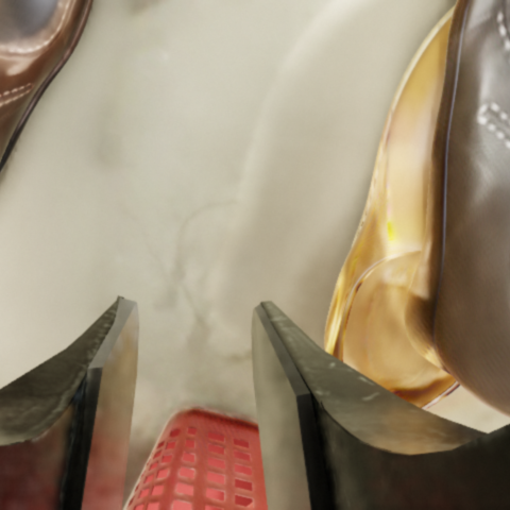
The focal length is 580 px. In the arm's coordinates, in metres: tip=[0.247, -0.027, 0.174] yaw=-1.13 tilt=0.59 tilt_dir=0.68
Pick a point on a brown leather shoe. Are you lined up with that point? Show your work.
Brown leather shoe: pixel (12, 54)
Spot straight below the gripper: (250, 154)
Offset right in the image ≈ -0.137 m
Offset up in the image ≈ 0.059 m
Image right, in the arm's axes = (cos(yaw), sin(yaw)) = (cos(-1.13), sin(-1.13)) = (0.427, -0.904)
Image up, in the arm's axes = (-sin(yaw), cos(yaw)) = (0.904, 0.427)
Move = offset right × image right + offset up × image up = -0.137 × (0.427, -0.904) + 0.059 × (0.904, 0.427) = (-0.005, 0.149) m
Target = tip + move = (0.247, -0.027) + (-0.005, 0.149) = (0.242, 0.122) m
Distance to move = √((-0.005)² + 0.149²) = 0.149 m
Lined up (within 0.02 m)? 0.149 ≥ 0.02, so no
